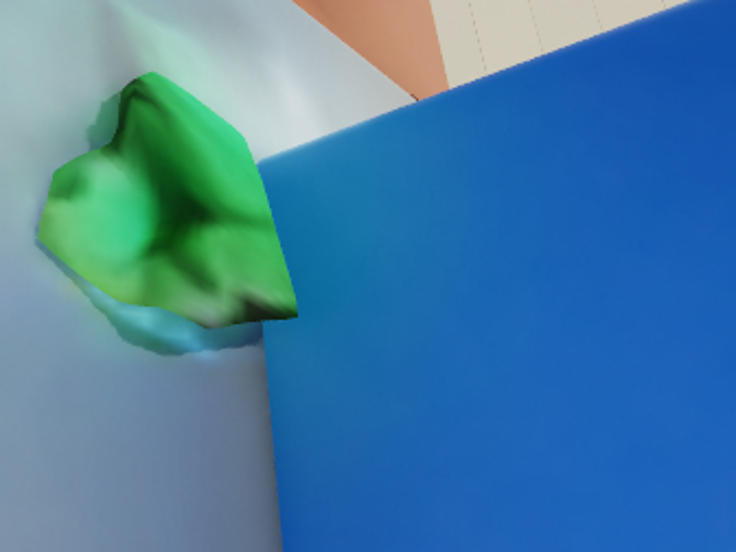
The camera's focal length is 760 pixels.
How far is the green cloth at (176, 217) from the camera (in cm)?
34.7
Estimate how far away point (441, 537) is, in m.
0.315
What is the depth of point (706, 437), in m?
0.286
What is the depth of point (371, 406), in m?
0.344
